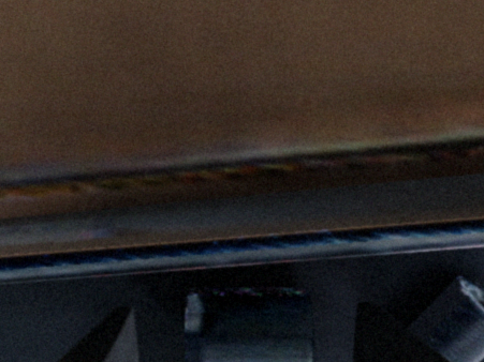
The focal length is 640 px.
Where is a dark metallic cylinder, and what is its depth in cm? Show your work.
Location: (282, 315)
Edge pixels: (184, 333), (314, 333)
Size in pixels = 314 − 184 = 130 px
Physical size ≈ 2.2 cm
Depth = focal length × physical size / size in pixels = 640 × 2.2 / 130 = 10.8 cm
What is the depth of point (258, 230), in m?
0.099
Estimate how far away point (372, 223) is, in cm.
9.7
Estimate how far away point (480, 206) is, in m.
0.102
